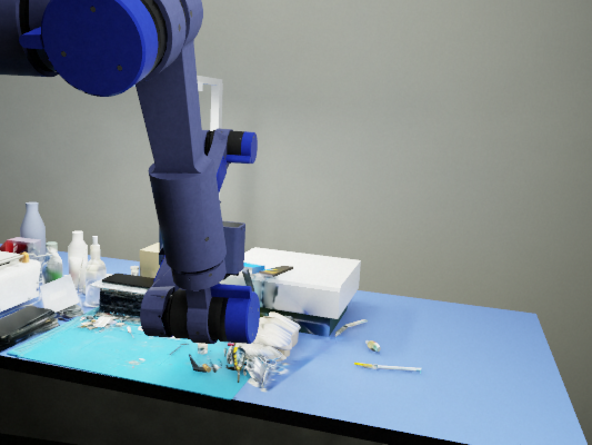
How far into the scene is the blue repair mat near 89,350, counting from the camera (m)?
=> 1.04 m
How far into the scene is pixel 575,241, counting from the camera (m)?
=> 1.63 m
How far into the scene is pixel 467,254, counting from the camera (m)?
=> 1.68 m
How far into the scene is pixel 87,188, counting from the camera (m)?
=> 1.83 m
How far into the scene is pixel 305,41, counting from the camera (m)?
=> 1.64 m
